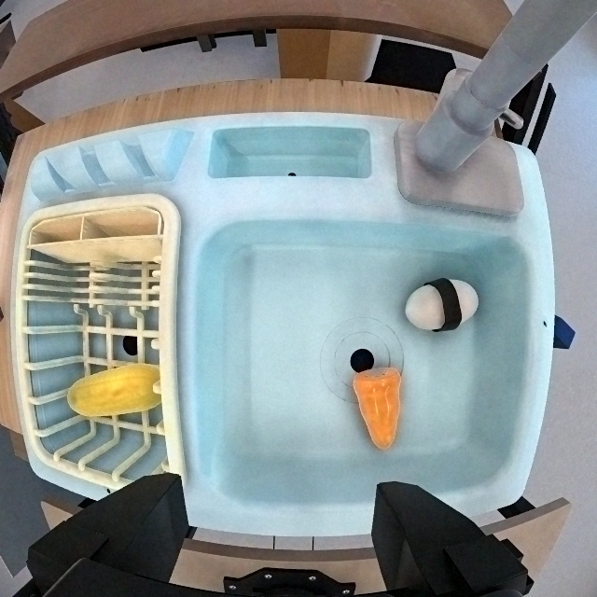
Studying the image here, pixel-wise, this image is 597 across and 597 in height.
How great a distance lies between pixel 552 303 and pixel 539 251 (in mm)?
36

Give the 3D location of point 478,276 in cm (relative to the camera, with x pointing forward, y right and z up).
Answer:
(21.0, 13.9, 1.7)

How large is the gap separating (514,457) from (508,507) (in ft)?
1.214

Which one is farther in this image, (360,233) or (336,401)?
(336,401)

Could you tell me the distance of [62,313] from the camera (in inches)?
7.57

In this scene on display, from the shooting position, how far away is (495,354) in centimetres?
18.7

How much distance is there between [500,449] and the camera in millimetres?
165

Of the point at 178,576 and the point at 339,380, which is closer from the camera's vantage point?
the point at 339,380

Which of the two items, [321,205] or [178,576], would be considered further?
[178,576]

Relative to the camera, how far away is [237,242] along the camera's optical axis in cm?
19.4

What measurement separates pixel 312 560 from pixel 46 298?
1.191 ft

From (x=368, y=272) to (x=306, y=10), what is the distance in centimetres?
21.6

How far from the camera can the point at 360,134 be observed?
0.540ft

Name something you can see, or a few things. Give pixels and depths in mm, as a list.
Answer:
- orange carrot toy (374, 396): 183 mm
- yellow dish rack (105, 236): 177 mm
- toy faucet spout (454, 124): 108 mm
- white sushi toy (454, 296): 179 mm

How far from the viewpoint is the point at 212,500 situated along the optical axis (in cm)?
15.3

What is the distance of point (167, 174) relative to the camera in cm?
15.2

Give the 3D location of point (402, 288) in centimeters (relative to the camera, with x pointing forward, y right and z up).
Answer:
(21.3, 7.5, 0.7)

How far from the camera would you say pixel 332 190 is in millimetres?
157
